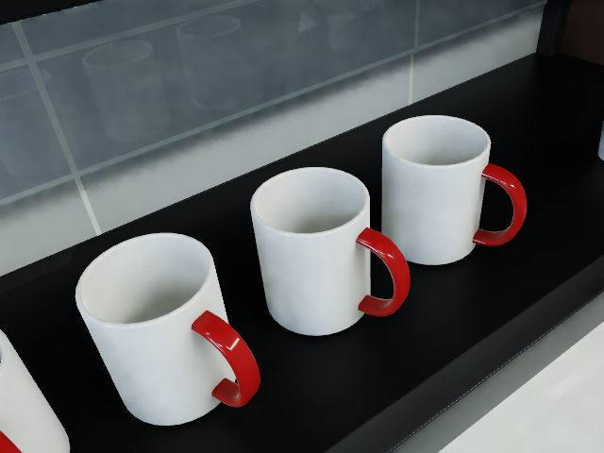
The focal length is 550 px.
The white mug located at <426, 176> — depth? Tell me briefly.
39.9 cm from the camera.
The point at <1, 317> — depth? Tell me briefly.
44.6 cm from the camera.
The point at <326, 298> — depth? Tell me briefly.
37.8 cm from the camera.
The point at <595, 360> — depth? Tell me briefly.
113.5 cm from the camera.
